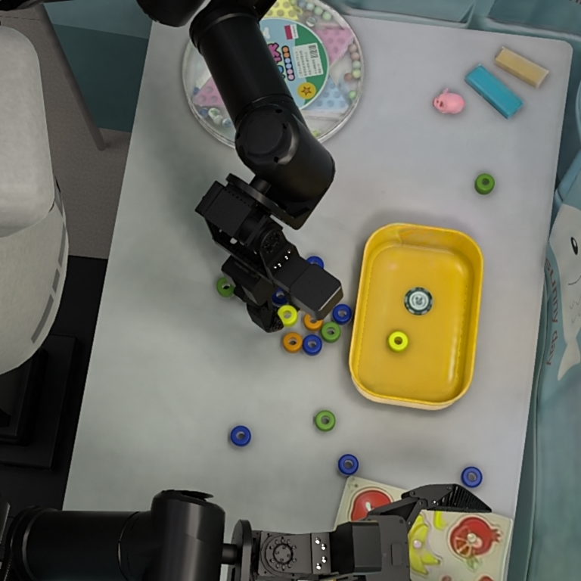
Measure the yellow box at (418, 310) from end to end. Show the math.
True size ~ 25.9 cm
Endpoints: (405, 406), (430, 226)
Size in the image = sqrt((430 - 405)**2 + (406 - 226)**2) = 182 px
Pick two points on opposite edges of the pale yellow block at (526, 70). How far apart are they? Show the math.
True size ~ 7.8 cm
Endpoints: (498, 54), (543, 80)
Size in the image = sqrt((543 - 498)**2 + (80 - 54)**2) = 52 px
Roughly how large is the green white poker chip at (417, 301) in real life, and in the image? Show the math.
True size ~ 4.1 cm
Endpoints: (408, 311), (428, 291)
Size in the image = sqrt((428 - 408)**2 + (311 - 291)**2) = 28 px
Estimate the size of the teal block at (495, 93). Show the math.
True size ~ 9.4 cm
Endpoints: (471, 71), (516, 112)
Size in the image = sqrt((516 - 471)**2 + (112 - 71)**2) = 61 px
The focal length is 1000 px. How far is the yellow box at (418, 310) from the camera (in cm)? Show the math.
Distance from the camera = focal length * true size / size in the image = 1000 * 25.9 / 182 = 142.3 cm
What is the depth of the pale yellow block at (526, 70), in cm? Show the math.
Distance from the camera = focal length * true size / size in the image = 1000 * 7.8 / 52 = 150.0 cm
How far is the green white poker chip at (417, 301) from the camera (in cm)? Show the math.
Distance from the camera = focal length * true size / size in the image = 1000 * 4.1 / 28 = 146.4 cm
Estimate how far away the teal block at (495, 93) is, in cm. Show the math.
Distance from the camera = focal length * true size / size in the image = 1000 * 9.4 / 61 = 154.1 cm
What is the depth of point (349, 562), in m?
0.91
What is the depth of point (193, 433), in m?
1.36
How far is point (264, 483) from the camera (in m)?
1.34
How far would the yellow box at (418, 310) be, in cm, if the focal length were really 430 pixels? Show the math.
Distance from the camera = focal length * true size / size in the image = 430 * 25.9 / 182 = 61.2 cm
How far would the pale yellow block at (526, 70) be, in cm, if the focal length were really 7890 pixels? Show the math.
Distance from the camera = focal length * true size / size in the image = 7890 * 7.8 / 52 = 1183.5 cm
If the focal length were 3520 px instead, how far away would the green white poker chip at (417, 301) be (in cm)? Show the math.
Distance from the camera = focal length * true size / size in the image = 3520 * 4.1 / 28 = 515.4 cm
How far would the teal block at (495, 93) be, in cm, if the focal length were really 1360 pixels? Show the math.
Distance from the camera = focal length * true size / size in the image = 1360 * 9.4 / 61 = 209.6 cm
